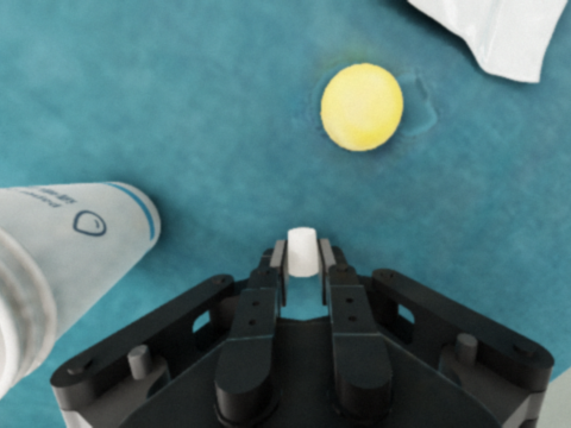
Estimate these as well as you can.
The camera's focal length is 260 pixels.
Prompt: What's the depth of pixel (186, 316) in this frame? Give it in inches. Roughly is fine.
Response: 4 inches

Prompt: Tell me how much more distant pixel (394, 203) is than pixel (23, 259). Give it in inches. Roughly is fine.
Response: 3 inches

Prompt: what depth is pixel (296, 206) at
Give it in inches. Roughly is fine.
Response: 7 inches

Prompt: What's the distance from my viewpoint to the yellow round toy located at (345, 114)? Give it in inches. Roughly is fine.
Response: 5 inches

Prompt: Pick the nearer of pixel (1, 277) and pixel (289, 391).
Response: pixel (289, 391)

Prompt: If I'm looking through this camera, how far away is pixel (38, 216)? Give it in inches. Roughly is fine.
Response: 4 inches

